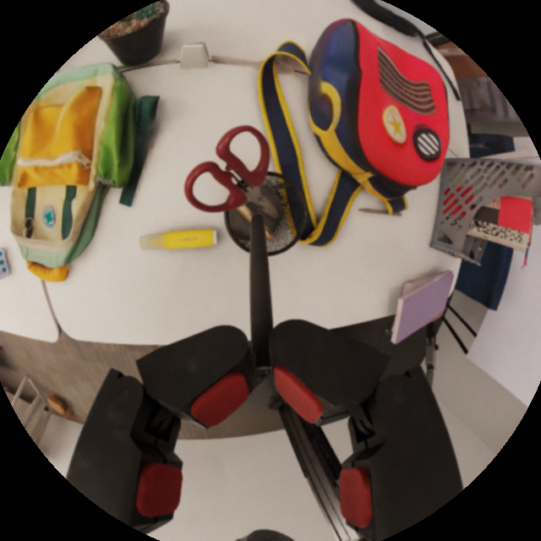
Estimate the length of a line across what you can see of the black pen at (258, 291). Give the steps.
Actual span ≈ 1.4 cm
Opposite edges: (249, 292), (271, 291)
Span in the image = √((271 - 249)² + (292 - 291)²) = 22 px
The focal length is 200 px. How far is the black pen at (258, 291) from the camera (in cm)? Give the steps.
Distance from the camera = focal length × actual span / span in the image = 200 × 1.4 / 22 = 12.7 cm
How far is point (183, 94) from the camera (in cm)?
20.1
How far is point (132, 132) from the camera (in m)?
0.18
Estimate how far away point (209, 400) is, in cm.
6.7
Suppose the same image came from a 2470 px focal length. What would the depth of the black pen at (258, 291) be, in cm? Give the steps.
Distance from the camera = focal length × actual span / span in the image = 2470 × 1.4 / 22 = 157.2 cm
